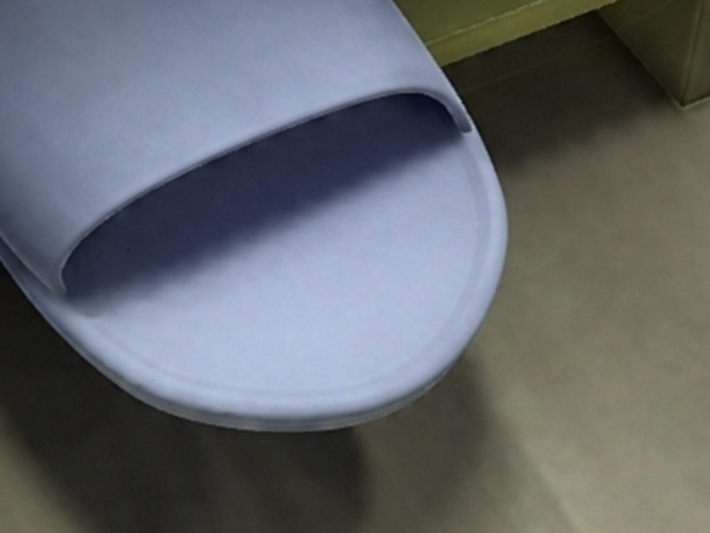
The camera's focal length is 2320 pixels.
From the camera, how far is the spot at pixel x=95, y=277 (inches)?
The spot at pixel x=95, y=277 lies at roughly 17.9 inches from the camera.

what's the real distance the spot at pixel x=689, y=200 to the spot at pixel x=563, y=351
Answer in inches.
The spot at pixel x=689, y=200 and the spot at pixel x=563, y=351 sit about 2.2 inches from each other.

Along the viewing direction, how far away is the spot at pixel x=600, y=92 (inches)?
The distance between the camera and the spot at pixel x=600, y=92 comes out to 22.9 inches.

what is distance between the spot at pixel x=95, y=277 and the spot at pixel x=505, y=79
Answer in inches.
The straight-line distance between the spot at pixel x=95, y=277 and the spot at pixel x=505, y=79 is 6.5 inches.

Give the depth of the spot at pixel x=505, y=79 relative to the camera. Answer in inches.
The image puts the spot at pixel x=505, y=79 at a depth of 23.0 inches.

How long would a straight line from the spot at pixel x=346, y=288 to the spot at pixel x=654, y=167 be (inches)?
In the real scene, the spot at pixel x=346, y=288 and the spot at pixel x=654, y=167 are separated by 5.3 inches, point to point.

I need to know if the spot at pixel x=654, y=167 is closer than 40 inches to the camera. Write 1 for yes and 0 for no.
1

